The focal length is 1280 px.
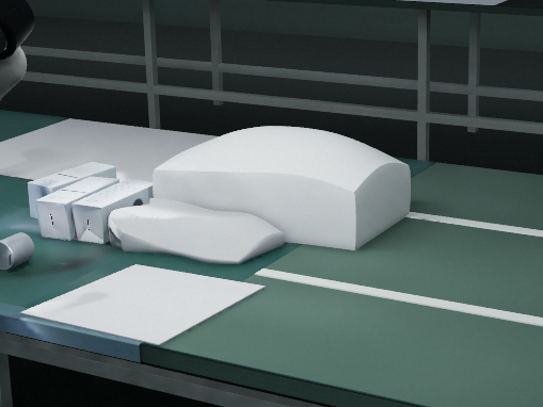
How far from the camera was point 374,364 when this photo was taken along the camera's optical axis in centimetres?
181.9

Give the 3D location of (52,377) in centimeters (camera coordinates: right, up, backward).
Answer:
(-60.7, -48.4, -356.0)

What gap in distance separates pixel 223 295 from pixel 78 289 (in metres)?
0.25

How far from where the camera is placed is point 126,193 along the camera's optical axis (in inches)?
95.02

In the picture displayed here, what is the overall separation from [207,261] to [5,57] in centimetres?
59.2

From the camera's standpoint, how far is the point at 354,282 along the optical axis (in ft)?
7.00

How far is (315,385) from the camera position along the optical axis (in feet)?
5.82

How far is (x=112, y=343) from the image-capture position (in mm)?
1936

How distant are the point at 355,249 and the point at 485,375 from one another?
1.818ft

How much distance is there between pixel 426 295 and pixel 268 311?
26.0 cm

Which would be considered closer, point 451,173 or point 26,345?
point 451,173

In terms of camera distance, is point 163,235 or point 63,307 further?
point 163,235

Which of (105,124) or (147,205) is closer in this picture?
(147,205)

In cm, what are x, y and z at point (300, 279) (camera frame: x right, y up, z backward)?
(4.8, -12.8, -214.6)

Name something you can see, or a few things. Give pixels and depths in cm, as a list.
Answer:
- cylinder (13, 253): 221.6 cm

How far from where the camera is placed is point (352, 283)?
2128mm

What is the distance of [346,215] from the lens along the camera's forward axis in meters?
2.27

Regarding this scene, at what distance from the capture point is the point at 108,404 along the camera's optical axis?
339.1cm
